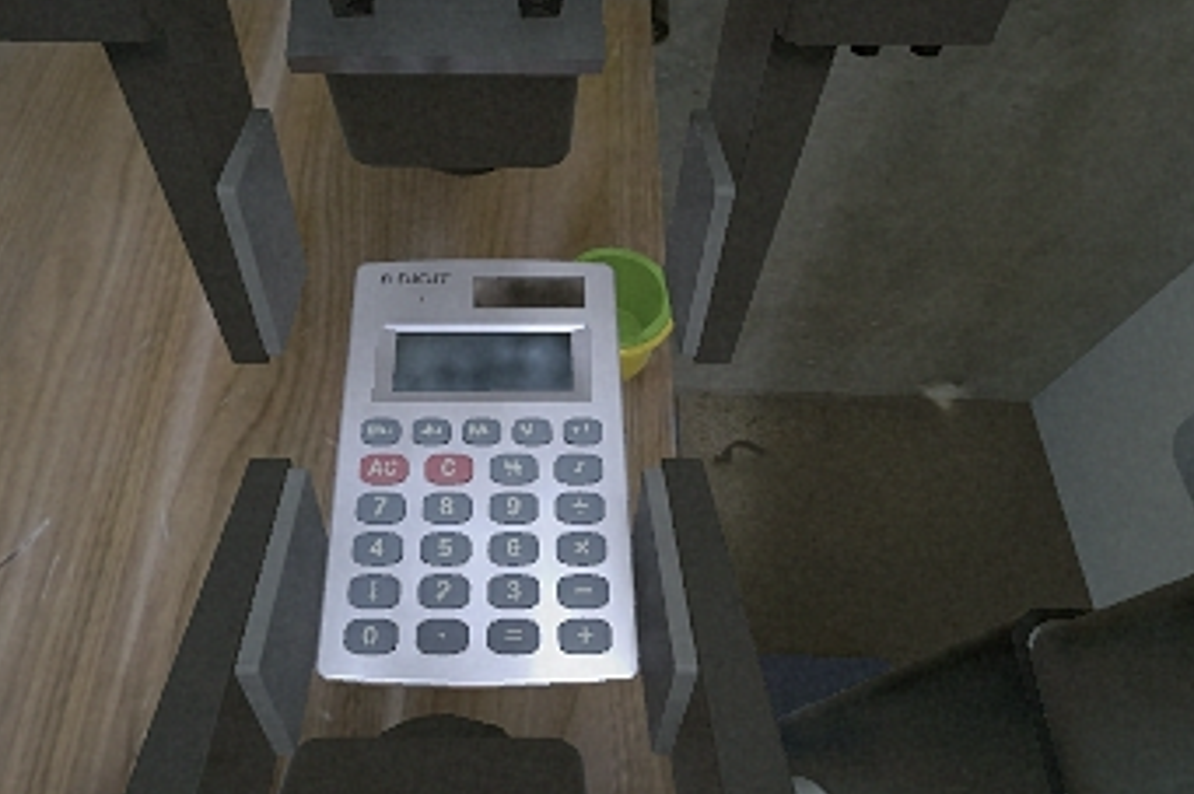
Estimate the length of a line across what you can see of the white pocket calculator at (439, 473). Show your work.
Actual size ≈ 5.4 cm
Edge pixels: (337, 473), (625, 473)
Size in pixels = 625 − 337 = 288 px
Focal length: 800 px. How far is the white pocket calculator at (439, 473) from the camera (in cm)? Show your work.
Depth = focal length × actual size / size in pixels = 800 × 5.4 / 288 = 15.0 cm
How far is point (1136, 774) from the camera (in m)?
0.32
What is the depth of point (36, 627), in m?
0.31
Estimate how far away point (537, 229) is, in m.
0.40
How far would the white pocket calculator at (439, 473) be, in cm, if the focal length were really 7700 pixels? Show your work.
Depth = focal length × actual size / size in pixels = 7700 × 5.4 / 288 = 144.4 cm
